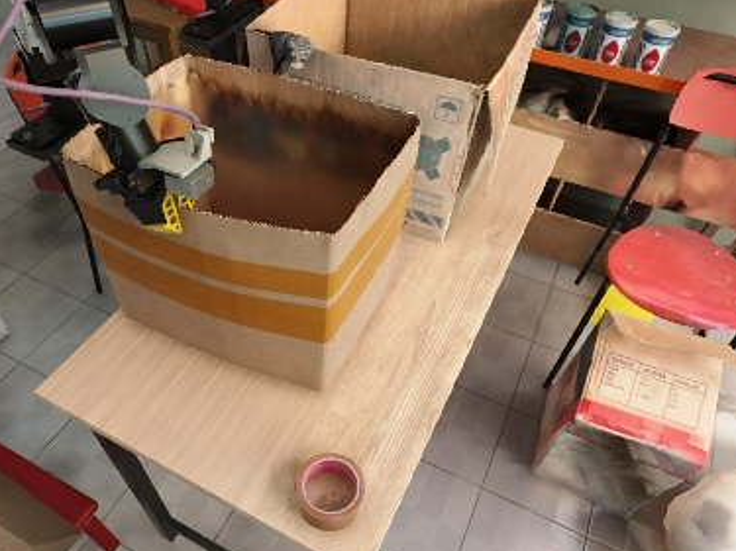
Tell me how far into the scene the cylindrical can seen at 654,40 sits, measured from the camera. A rough figure will do.
5 ft
closer one? the spot at 658,367 / the red seat seen at 697,269
the spot at 658,367
Give me the depth of the cardboard box seen at 595,444. A rough figure will do.
4 ft
Farther one, the spot at 691,34 or the spot at 122,312?
the spot at 691,34
Work out how far the spot at 680,536 is from the camera's viewpoint. A rough figure will do.
5 ft
Give me the range from the camera to the spot at 660,238. A rough figure will do.
6 ft
I want the one farther from the camera, the spot at 607,2 or the spot at 289,471.
the spot at 607,2
